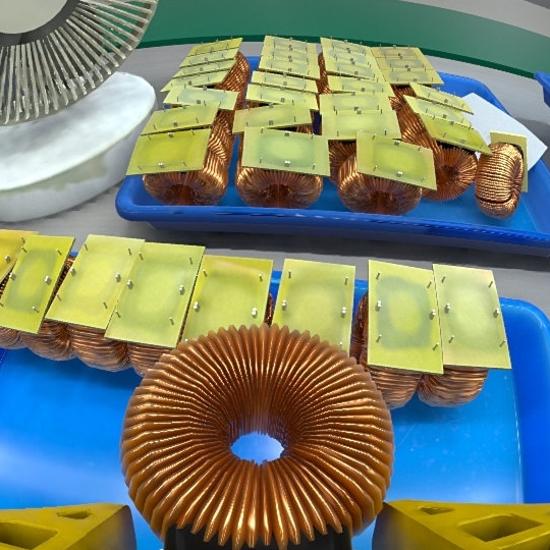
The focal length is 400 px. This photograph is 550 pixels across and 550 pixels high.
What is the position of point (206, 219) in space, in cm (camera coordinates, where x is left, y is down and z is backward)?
(4.0, -3.2, -22.9)

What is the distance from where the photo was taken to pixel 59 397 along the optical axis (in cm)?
18.3

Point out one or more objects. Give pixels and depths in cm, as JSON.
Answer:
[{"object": "white desk fan", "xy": [58, 143], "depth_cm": 26.9}, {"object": "finished coil", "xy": [339, 431], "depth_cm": 6.7}]

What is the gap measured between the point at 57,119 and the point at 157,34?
1.083 feet

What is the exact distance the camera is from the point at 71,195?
0.885 feet

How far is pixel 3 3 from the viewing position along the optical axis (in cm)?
16.9

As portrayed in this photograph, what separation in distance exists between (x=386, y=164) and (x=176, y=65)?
1.182ft

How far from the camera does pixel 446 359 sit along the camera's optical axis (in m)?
0.141

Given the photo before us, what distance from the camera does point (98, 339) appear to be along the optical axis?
0.523 feet

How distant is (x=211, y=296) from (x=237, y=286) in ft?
0.037

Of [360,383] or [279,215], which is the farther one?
[279,215]

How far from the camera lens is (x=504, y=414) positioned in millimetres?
181

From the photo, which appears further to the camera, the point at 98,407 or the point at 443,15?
the point at 443,15

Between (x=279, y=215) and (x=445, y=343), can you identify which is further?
(x=279, y=215)

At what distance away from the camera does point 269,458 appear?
17.0 centimetres

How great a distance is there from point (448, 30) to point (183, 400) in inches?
30.19

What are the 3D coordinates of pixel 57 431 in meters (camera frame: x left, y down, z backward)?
(0.110, 0.079, -0.172)

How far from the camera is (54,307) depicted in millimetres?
151
